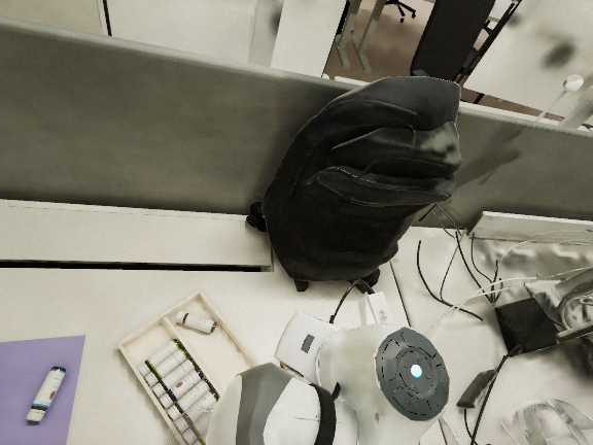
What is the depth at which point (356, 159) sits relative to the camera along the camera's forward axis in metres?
0.58

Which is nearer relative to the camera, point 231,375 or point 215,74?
point 215,74

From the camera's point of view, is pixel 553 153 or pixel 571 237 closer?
pixel 553 153

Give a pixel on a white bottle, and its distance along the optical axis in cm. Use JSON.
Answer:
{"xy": [183, 387], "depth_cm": 61.1}

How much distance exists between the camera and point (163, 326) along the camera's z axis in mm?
687

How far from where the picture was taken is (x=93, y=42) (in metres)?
0.53

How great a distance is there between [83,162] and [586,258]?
158.6 centimetres

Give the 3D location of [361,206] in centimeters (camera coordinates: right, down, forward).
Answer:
(13.6, -3.3, 68.5)

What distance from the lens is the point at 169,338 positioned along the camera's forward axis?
2.218ft

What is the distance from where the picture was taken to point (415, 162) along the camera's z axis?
576 mm

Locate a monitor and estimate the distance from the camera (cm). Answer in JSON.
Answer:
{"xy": [590, 322], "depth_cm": 74.3}

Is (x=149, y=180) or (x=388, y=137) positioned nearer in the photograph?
(x=388, y=137)

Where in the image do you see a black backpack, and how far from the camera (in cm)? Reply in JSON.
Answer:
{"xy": [346, 184], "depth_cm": 59.1}

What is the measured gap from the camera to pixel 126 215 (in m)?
0.81

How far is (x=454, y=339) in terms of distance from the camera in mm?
841

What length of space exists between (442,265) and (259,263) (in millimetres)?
545

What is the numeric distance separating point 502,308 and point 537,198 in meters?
0.38

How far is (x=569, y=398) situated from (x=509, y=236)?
0.51 metres

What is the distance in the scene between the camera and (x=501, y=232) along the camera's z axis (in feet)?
3.64

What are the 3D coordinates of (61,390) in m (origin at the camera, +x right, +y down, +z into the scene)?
(-0.403, 0.289, 0.585)
